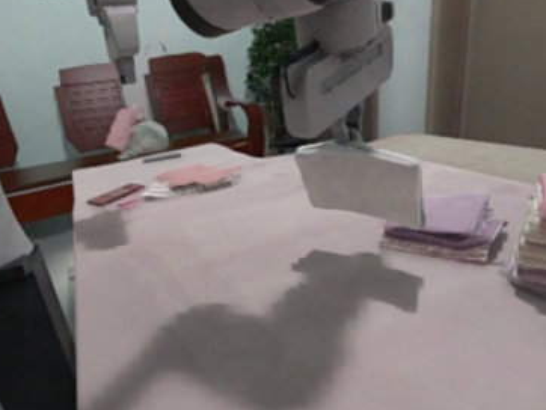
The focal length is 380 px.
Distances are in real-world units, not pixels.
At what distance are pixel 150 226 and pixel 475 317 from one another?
62.2cm

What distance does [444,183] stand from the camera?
0.910m

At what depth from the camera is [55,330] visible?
2.310 feet

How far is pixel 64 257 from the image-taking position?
6.079 feet

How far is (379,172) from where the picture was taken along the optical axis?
0.489m

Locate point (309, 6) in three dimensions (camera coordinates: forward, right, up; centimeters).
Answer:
(34.1, 2.8, 17.2)

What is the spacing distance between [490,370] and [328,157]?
304mm

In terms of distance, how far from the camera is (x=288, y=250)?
2.146ft

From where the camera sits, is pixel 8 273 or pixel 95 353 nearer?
pixel 95 353

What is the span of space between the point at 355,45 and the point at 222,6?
150mm

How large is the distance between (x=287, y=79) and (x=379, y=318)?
0.302 m

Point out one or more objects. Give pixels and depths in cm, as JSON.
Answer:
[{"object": "folded lilac cloth", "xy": [454, 211], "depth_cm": 61.1}]

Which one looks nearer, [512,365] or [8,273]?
[512,365]

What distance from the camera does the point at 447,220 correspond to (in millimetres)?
595

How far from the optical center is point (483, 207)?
1.983 feet

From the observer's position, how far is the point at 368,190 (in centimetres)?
52.5

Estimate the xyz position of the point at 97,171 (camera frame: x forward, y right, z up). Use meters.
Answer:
(1.356, -0.670, 0.126)
